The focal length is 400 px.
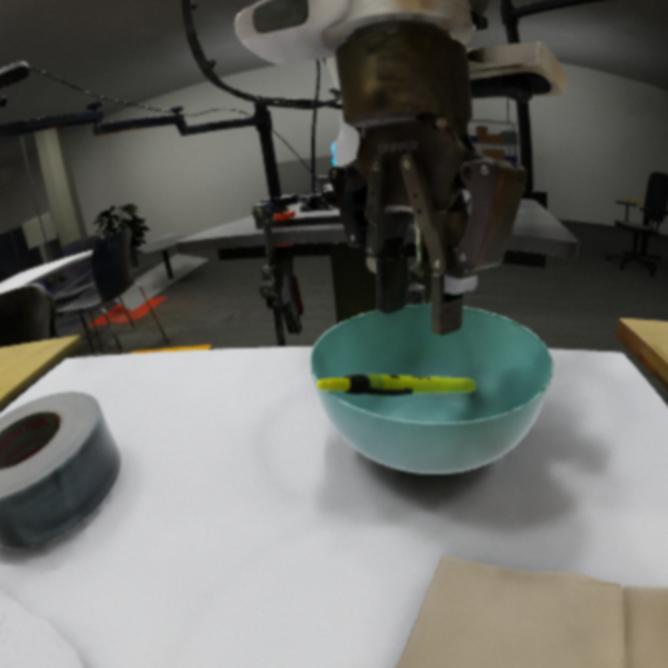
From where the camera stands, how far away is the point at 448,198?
0.682ft

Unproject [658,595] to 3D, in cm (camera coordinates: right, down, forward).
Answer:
(18.4, 12.6, 13.3)

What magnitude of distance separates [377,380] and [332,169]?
0.147 m

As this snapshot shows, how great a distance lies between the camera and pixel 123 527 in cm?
21.6

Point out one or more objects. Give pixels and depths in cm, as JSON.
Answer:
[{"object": "chair", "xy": [100, 247], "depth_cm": 177.1}, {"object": "grey tape roll", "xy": [24, 456], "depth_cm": 26.5}]

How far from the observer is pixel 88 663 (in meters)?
0.123

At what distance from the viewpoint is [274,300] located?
1.856ft

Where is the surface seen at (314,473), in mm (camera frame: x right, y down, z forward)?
(-13, 94, 260)

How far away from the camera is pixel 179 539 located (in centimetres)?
20.8

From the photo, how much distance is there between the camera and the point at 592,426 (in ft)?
0.908

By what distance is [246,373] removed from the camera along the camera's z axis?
1.327 feet

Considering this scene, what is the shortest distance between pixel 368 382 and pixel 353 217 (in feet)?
0.366

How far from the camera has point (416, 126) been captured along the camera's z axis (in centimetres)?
19.5

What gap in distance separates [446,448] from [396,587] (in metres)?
0.078

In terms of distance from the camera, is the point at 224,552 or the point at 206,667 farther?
the point at 224,552

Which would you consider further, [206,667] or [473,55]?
[473,55]

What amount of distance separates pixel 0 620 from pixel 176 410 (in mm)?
243

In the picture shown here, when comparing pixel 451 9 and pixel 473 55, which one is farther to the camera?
pixel 473 55
